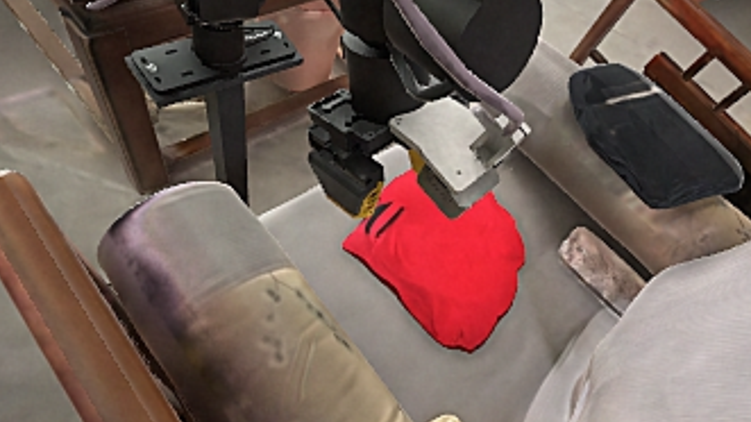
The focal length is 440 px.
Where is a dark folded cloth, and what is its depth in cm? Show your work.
Position in the image: (659, 171)
Opposite edges: (579, 70), (706, 197)
Size in the image = √((706 − 579)² + (197 − 70)²) = 180 px
Actual size ≈ 24.6 cm
Distance = focal length × actual size ÷ size in the image = 440 × 24.6 ÷ 180 = 60.1 cm
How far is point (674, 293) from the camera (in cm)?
52.5
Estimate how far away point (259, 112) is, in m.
1.105
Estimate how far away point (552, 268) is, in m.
0.681
